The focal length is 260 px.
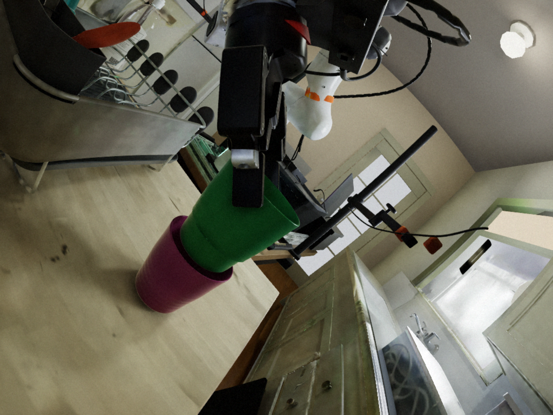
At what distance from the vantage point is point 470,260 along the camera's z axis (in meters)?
0.299

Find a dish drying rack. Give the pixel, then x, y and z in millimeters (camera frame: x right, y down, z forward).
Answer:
(137,134), at (-155, -81, 253)

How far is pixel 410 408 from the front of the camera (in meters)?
0.457

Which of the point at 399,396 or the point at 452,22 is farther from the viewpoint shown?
the point at 399,396

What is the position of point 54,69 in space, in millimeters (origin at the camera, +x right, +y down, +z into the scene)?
(-151, -94, 112)

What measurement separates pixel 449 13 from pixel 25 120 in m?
0.306

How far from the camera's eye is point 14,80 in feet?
0.317

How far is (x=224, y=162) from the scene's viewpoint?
82.0 cm

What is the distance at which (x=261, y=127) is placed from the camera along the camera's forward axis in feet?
0.474

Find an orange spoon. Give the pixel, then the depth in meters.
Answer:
[120,29], 0.124 meters

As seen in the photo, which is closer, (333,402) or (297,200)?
(333,402)

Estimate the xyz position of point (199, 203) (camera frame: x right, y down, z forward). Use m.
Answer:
(-0.062, -0.003, 0.203)

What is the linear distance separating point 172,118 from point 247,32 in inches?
6.44

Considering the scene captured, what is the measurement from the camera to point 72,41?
0.108m

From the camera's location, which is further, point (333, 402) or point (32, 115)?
point (333, 402)

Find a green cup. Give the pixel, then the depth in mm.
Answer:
(231, 228), 189 mm

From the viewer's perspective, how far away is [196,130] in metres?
0.384

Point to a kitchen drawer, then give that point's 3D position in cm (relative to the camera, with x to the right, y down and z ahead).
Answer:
(296,398), at (6.8, 63.7, 70.4)

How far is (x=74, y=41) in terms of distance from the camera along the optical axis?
0.109 m

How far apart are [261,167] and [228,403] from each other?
3.163 ft

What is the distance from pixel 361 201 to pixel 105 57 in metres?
0.916
